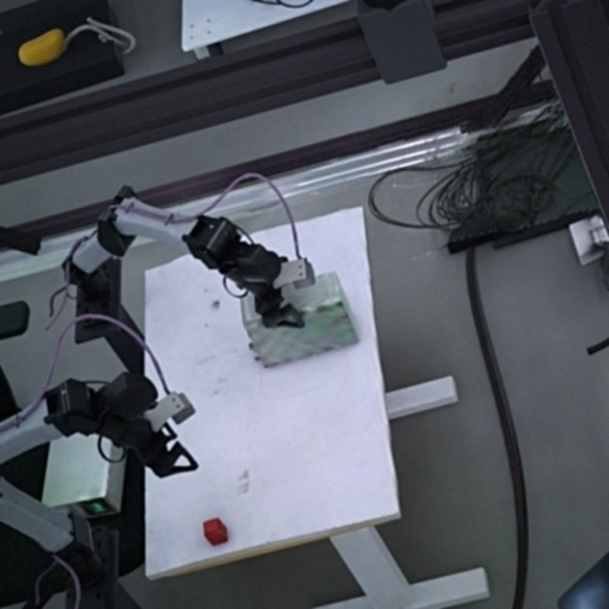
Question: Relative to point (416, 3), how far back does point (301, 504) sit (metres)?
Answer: 1.80 m.

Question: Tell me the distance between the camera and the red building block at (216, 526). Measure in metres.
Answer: 2.96 m.

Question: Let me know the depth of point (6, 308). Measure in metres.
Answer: 3.40 m.

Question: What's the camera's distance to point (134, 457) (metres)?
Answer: 3.35 m.

